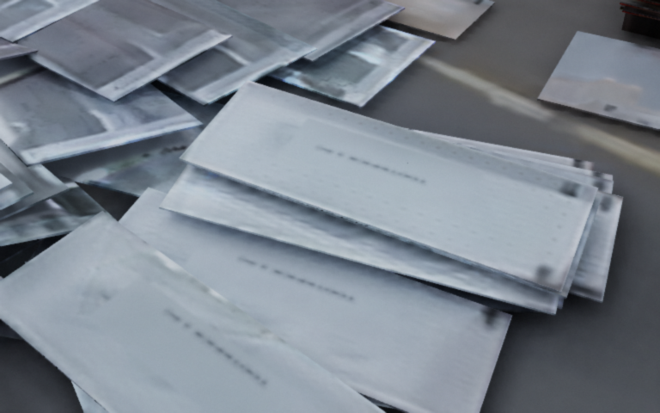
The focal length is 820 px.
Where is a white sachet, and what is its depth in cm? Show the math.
Location: (367, 183)
Edges: (217, 114), (579, 240)
Size in pixels = sqrt((579 - 217)**2 + (240 - 114)**2) = 383 px
True size ~ 9.3 cm
Depth = focal length * true size / size in pixels = 820 * 9.3 / 383 = 19.9 cm
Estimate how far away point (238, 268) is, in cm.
18.4
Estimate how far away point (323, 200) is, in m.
0.187
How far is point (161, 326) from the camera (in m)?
0.169
